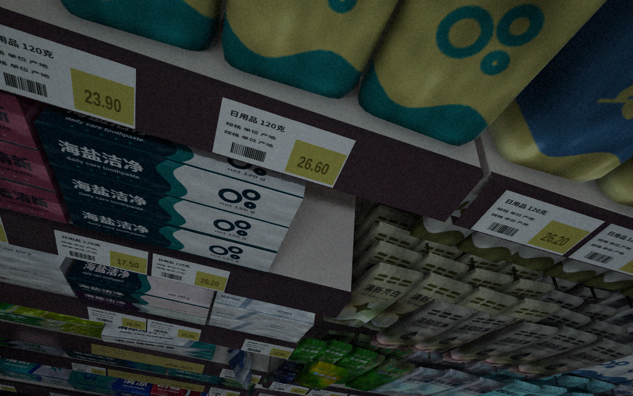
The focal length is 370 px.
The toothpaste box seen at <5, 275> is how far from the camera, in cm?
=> ~52.6 cm
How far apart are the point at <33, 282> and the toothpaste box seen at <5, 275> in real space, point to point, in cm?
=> ~3.6 cm
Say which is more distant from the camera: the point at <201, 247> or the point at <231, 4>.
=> the point at <201, 247>
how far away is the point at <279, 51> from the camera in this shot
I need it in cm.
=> ~22.0 cm
